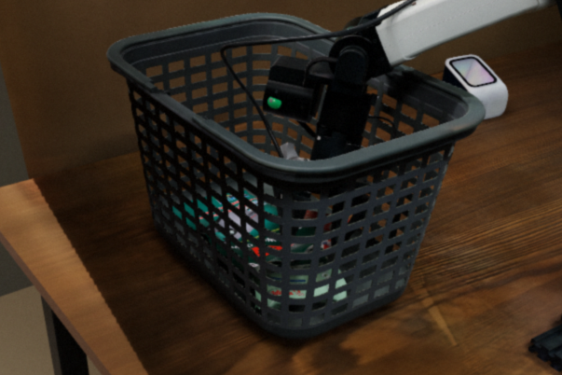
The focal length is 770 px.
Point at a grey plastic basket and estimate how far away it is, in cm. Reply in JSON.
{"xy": [456, 106], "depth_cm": 88.3}
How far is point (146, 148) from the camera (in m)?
1.080
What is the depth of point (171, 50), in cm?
104.7
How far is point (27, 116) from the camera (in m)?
1.224
